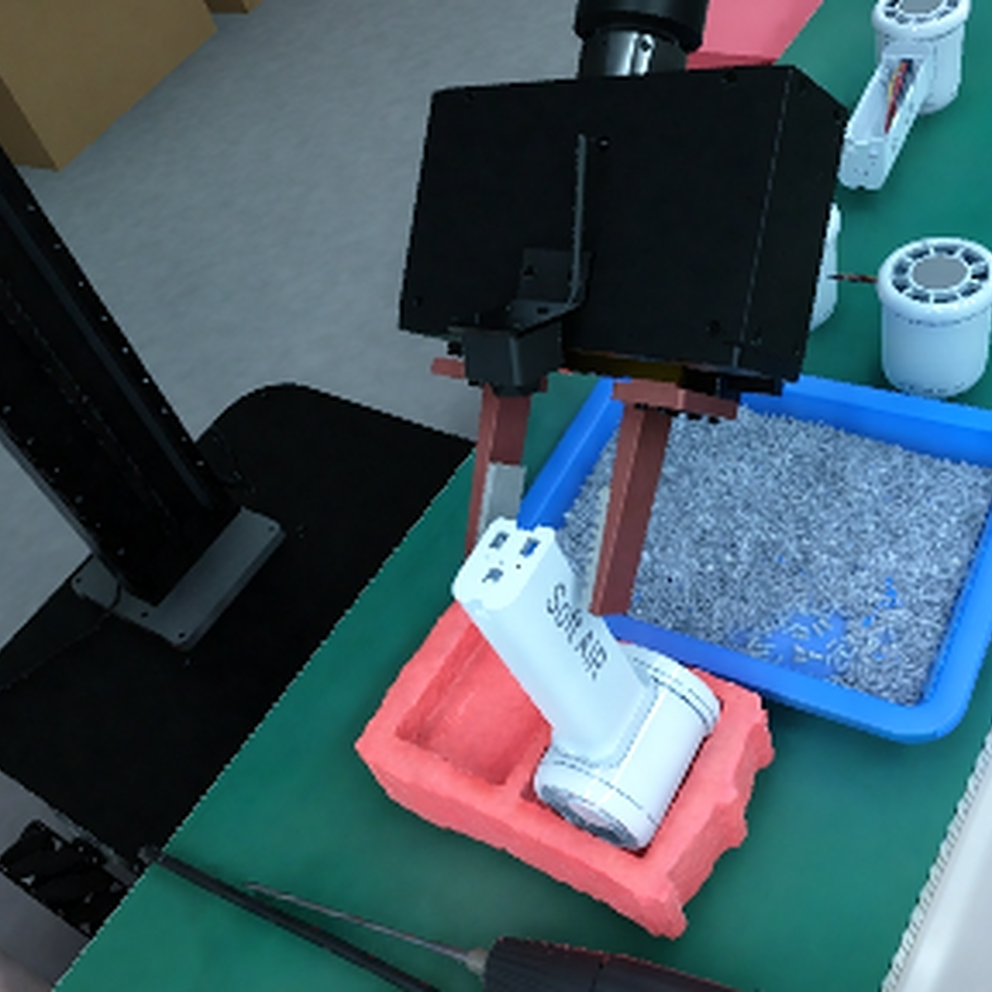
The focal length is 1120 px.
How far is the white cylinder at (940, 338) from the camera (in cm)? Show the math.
Actual size ~ 7.8 cm
Endpoints: (904, 248), (962, 392)
Size in pixels = sqrt((962 - 904)**2 + (392 - 248)**2) = 155 px
Distance from the camera = focal length * actual size / size in pixels = 1120 * 7.8 / 155 = 56.4 cm
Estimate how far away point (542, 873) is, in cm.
46.4
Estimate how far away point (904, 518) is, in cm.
52.2
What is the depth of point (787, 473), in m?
0.556
